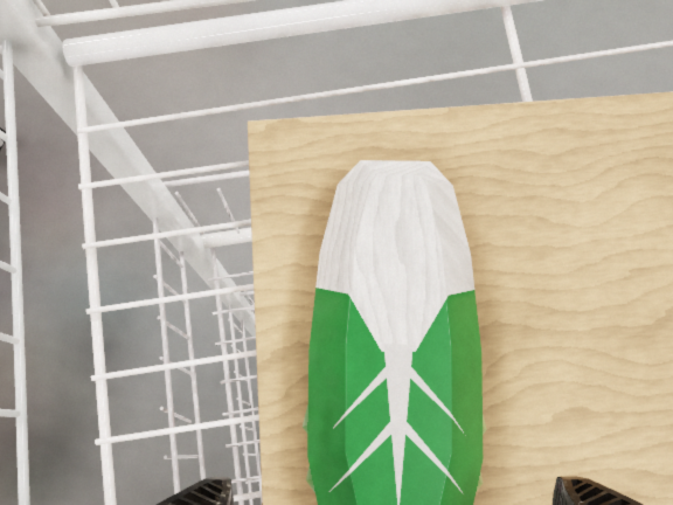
<question>Please identify which of the white wire rack seen at (81, 101) and the cabbage seen at (404, 239) is nearest the camera. Answer in a sentence.</question>
<answer>Between the white wire rack seen at (81, 101) and the cabbage seen at (404, 239), the one closer to the camera is the cabbage.</answer>
<question>The point at (172, 54) and the point at (388, 18): which one is nearer to the camera? Answer in a sentence.</question>
<answer>Of the two, the point at (172, 54) and the point at (388, 18), the one nearest the camera is the point at (388, 18).</answer>
<question>Which is farther from the spot the photo was taken from, the point at (481, 94) or the point at (652, 250)? Answer in a sentence.</question>
<answer>Between the point at (652, 250) and the point at (481, 94), the one that lies farther from the camera is the point at (481, 94).</answer>
<question>Tell me how far into the scene the point at (583, 73) sits, measured from the camera. Answer in a sentence.</question>
<answer>By my estimate, the point at (583, 73) is 121.2 centimetres from the camera.</answer>
<question>What's the distance from my viewpoint to the point at (68, 340)? Answer in a sentence.</question>
<answer>The point at (68, 340) lies at roughly 111.6 centimetres from the camera.</answer>
<question>Between the white wire rack seen at (81, 101) and the cabbage seen at (404, 239), what's the distance? Answer in a sentence.</question>
<answer>The actual distance between the white wire rack seen at (81, 101) and the cabbage seen at (404, 239) is close to 14.3 centimetres.</answer>
<question>How much distance lies between the point at (388, 18) and the point at (583, 73), point to point? Answer in a sentence.</question>
<answer>The point at (388, 18) and the point at (583, 73) are 103.6 centimetres apart.</answer>
